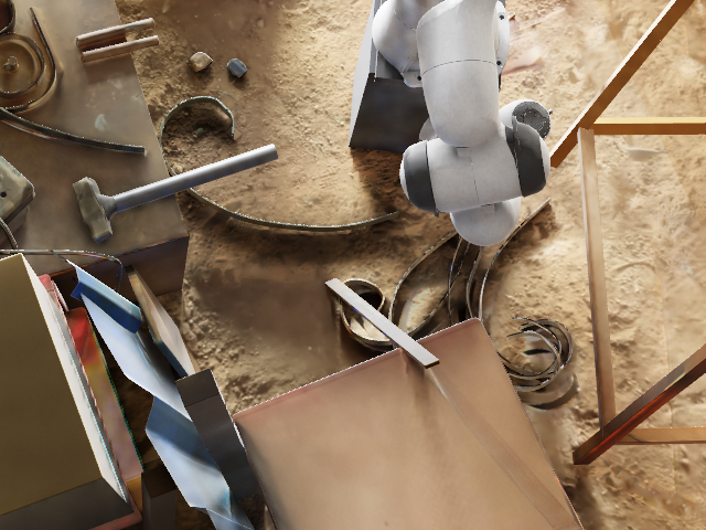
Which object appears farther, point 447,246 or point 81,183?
point 447,246

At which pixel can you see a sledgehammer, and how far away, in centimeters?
[89,201], 321.0 centimeters

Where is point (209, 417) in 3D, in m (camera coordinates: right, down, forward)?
(-0.195, 0.207, 2.805)

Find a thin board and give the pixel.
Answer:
[163,322]

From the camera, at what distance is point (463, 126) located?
2936 mm

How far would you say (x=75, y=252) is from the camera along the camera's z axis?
3181mm

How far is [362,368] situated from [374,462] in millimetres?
146

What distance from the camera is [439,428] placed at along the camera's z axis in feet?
10.276

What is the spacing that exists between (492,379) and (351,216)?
24.34 inches

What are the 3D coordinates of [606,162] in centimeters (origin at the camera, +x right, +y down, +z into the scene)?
(45.6, -18.4, 373.3)

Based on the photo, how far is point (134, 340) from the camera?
3260 mm

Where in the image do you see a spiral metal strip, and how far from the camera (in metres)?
(28,91), 3.275 metres

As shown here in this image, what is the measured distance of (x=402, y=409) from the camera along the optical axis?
10.293 feet

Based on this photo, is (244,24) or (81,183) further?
(244,24)

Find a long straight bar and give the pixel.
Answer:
[371,311]

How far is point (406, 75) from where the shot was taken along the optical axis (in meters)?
3.330

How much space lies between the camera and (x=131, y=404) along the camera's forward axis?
354.2 centimetres

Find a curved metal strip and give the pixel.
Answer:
(141, 148)

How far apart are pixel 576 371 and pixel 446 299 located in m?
0.259

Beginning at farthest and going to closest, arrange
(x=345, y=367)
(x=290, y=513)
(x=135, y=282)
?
(x=345, y=367), (x=135, y=282), (x=290, y=513)

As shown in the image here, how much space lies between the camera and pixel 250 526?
3466 millimetres

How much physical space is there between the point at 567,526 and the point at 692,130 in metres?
0.830

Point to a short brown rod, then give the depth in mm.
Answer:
[103, 34], 3309 mm
